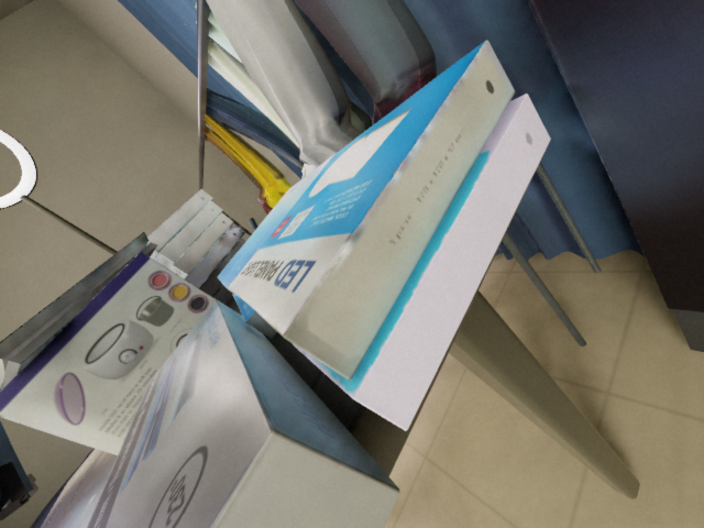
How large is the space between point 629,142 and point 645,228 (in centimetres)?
15.1

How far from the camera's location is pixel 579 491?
53.4 cm

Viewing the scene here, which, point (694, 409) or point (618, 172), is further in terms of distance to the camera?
point (694, 409)

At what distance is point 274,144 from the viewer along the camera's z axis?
40.69 inches

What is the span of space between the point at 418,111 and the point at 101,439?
0.47m

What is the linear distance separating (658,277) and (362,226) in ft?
2.00

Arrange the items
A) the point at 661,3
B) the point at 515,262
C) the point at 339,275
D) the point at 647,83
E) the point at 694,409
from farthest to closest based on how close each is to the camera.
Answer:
the point at 515,262, the point at 694,409, the point at 647,83, the point at 661,3, the point at 339,275

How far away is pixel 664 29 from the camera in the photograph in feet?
0.79

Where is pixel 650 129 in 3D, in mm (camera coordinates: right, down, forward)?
(328, -148, 300)

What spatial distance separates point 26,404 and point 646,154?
2.465ft

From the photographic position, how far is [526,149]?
14.1 centimetres

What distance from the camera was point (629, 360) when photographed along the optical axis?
1.973 ft

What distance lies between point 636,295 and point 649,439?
1.068 ft

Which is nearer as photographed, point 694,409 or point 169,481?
point 169,481

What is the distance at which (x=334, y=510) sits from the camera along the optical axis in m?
0.08

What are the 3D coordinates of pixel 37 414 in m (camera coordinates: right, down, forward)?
(-0.343, 0.164, 0.298)

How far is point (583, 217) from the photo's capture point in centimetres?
68.8

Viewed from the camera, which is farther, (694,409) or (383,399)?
(694,409)

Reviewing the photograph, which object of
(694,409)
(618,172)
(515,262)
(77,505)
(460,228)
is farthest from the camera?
(515,262)

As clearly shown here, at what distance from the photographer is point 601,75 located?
287 mm

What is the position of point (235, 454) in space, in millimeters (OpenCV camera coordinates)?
(-32, 53, 76)

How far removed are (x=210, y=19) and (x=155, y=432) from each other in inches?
29.51

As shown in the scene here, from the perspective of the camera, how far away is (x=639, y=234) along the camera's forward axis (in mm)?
405
